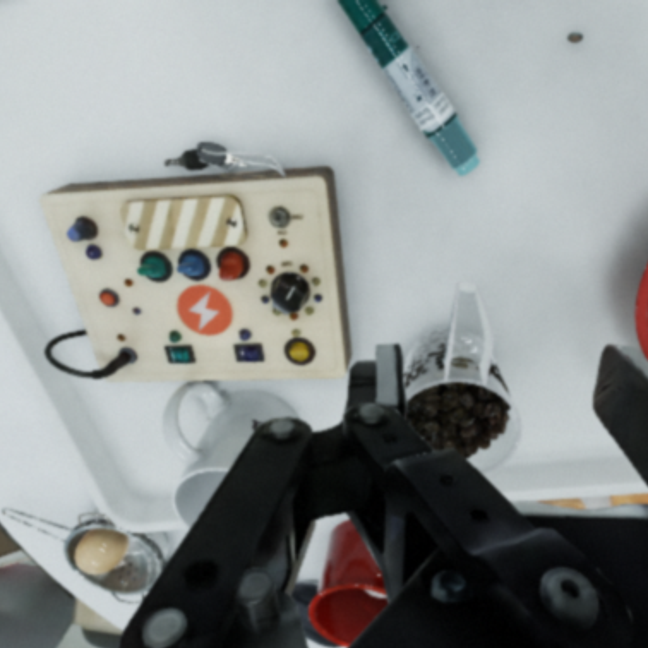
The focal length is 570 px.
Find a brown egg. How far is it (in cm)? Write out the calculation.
Pixel: (95, 558)
Edge pixels: (75, 551), (126, 551)
Apparent size = 126 - 75 = 51 px
Actual size: about 4.7 cm
Depth = focal length * actual size / apparent size = 570 * 4.7 / 51 = 52.5 cm
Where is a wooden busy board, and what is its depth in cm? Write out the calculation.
Pixel: (273, 273)
Edge pixels: (66, 279), (342, 254)
Apparent size = sqrt((342 - 66)^2 + (279 - 254)^2) = 277 px
Actual size: about 20.0 cm
Depth = focal length * actual size / apparent size = 570 * 20.0 / 277 = 41.2 cm
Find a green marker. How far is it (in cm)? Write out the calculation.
Pixel: (412, 78)
Edge pixels: (372, 21), (471, 170)
Apparent size = sqrt((471 - 372)^2 + (170 - 21)^2) = 179 px
Actual size: about 10.1 cm
Depth = focal length * actual size / apparent size = 570 * 10.1 / 179 = 32.2 cm
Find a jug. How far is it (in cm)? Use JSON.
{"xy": [458, 338], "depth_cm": 35.7}
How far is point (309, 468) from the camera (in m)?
0.111
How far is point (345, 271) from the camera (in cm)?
41.2
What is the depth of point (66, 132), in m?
0.384
